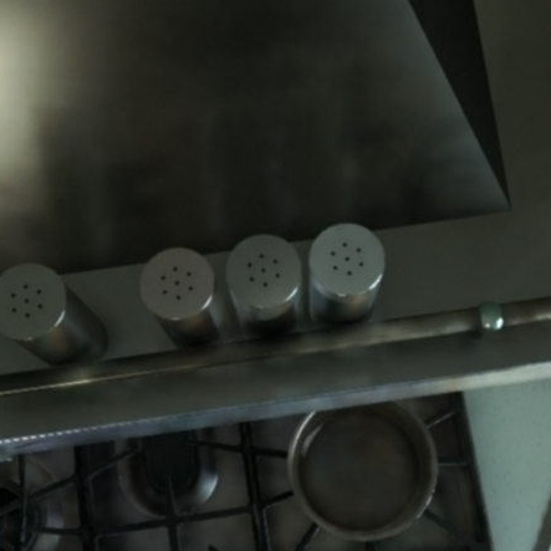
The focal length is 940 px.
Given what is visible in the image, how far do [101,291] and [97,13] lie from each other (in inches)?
5.67

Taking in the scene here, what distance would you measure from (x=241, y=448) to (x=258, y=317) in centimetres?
82.9

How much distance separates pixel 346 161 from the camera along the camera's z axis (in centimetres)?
43.2

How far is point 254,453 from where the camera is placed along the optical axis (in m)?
1.19

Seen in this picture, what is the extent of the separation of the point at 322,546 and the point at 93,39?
0.97 metres

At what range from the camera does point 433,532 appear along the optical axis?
4.027ft

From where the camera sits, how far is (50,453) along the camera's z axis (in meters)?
1.28

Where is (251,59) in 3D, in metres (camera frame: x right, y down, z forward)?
(-0.010, -0.090, 0.391)

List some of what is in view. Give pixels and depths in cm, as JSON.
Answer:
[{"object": "silver pot", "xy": [381, 443], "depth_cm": 118.5}, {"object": "metal shaker", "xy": [342, 264], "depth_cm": 37.4}]

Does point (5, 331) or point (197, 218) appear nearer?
point (5, 331)

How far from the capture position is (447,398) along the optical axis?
1233mm

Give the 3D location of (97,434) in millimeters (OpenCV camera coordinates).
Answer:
(-87, 78, 460)

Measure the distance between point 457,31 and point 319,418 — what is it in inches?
30.24

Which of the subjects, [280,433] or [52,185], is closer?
[52,185]

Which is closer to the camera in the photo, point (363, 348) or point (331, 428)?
point (363, 348)

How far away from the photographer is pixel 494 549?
3.872 ft

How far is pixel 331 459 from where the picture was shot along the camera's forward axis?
1.18 metres

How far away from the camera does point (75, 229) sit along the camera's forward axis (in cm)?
44.4
